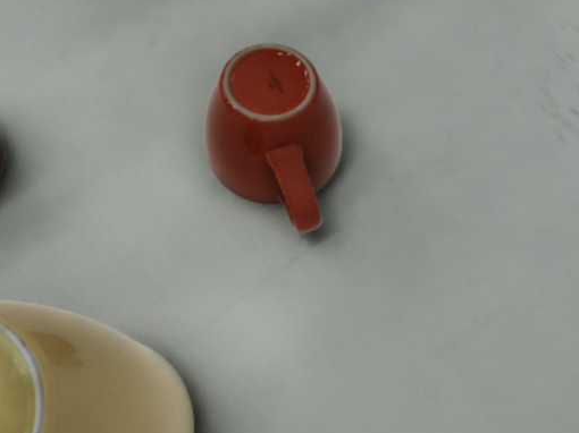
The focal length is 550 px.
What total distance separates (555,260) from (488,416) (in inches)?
3.22

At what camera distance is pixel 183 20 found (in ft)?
1.007

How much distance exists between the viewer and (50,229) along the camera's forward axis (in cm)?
26.5

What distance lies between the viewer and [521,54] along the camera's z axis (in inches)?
11.71

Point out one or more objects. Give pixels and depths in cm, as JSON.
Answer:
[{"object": "small red cup", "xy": [248, 130], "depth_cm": 22.5}]

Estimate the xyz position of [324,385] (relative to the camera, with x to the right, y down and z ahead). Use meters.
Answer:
(0.016, 0.071, 0.237)

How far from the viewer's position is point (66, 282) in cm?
25.6

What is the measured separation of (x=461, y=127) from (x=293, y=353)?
144 mm

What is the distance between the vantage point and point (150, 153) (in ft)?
0.912

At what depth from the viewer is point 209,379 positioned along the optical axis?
240 mm

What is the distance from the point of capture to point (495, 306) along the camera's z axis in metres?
0.246

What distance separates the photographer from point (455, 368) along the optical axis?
0.777ft

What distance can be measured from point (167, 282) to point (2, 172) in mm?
93

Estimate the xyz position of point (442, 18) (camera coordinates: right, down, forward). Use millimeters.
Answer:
(90, -117, 307)

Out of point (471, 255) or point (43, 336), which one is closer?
point (43, 336)

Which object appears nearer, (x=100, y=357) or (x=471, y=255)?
(x=100, y=357)

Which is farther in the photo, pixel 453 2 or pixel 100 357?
pixel 453 2

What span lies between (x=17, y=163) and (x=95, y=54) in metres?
0.068
